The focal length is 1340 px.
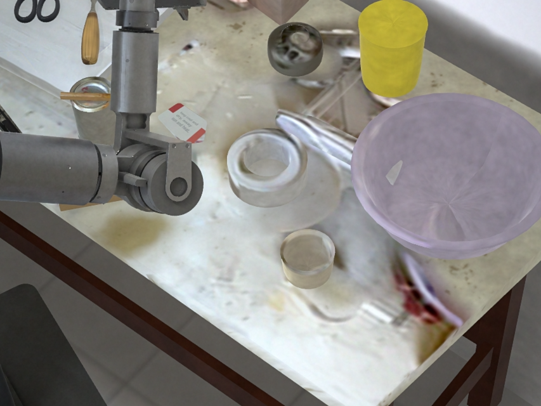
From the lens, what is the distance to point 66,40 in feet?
7.125

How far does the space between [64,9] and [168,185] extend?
680mm

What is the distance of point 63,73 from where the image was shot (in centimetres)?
213.3

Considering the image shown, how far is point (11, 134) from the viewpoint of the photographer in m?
1.593

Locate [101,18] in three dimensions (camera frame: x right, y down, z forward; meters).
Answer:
(-0.275, -0.301, 2.193)

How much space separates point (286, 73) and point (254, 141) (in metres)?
0.186

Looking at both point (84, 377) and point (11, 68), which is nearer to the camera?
point (11, 68)

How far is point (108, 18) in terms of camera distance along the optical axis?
7.193 ft

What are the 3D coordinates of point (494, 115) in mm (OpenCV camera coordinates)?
(334, -131, 1999)

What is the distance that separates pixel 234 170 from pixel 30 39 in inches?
17.38

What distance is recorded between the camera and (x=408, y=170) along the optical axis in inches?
80.22

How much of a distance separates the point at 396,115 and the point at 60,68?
1.794 ft

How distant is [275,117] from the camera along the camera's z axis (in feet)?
6.893

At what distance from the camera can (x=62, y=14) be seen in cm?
220.6

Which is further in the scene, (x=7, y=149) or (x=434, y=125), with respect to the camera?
(x=434, y=125)

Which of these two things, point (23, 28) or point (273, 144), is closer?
point (273, 144)

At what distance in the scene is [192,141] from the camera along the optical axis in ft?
6.868

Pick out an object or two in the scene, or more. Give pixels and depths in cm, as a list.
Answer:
- yellow tub (396,47): 204.1 cm
- short beige cylinder (297,250): 194.7 cm
- lilac basin (446,203): 199.5 cm
- dark pot (290,56): 214.3 cm
